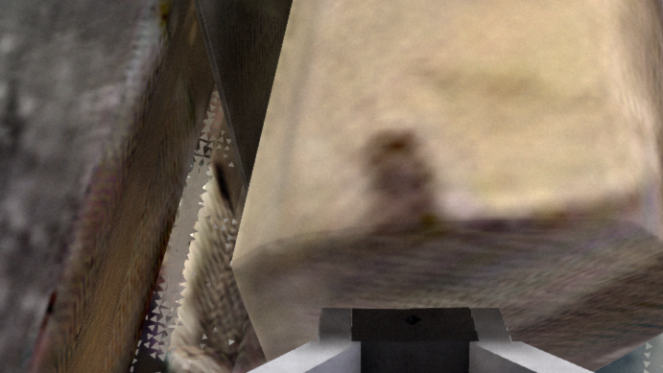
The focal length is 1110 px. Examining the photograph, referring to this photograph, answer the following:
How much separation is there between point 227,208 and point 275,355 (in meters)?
0.090

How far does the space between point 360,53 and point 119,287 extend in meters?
0.096

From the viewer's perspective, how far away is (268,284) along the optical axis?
0.579 ft

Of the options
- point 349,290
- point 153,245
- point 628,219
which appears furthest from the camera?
point 153,245

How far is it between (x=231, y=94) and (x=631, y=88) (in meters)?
0.084

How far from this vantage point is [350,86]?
0.174m

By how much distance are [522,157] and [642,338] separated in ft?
0.229

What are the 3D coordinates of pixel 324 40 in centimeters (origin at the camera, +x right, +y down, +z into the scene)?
(-0.1, -2.3, 17.8)

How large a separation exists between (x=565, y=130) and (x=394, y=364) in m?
0.044

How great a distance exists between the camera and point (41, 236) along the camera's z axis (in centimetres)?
22.7

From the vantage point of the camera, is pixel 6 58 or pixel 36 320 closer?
pixel 36 320

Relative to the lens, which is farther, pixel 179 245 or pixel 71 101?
pixel 179 245

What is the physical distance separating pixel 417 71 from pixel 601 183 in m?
0.033

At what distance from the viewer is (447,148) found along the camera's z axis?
16.8 centimetres

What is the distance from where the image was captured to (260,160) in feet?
0.559

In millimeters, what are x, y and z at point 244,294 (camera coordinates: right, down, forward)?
(-14, 17, 176)

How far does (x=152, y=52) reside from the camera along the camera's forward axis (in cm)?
24.3

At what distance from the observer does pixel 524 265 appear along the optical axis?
0.177 m

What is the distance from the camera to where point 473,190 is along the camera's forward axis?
0.165 metres

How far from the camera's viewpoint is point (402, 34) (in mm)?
177

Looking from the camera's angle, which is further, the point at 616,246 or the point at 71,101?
the point at 71,101

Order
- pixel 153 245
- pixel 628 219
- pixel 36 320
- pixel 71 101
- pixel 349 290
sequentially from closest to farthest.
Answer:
1. pixel 628 219
2. pixel 349 290
3. pixel 36 320
4. pixel 71 101
5. pixel 153 245

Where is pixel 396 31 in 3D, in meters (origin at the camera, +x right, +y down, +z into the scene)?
(0.010, -0.025, 0.177)
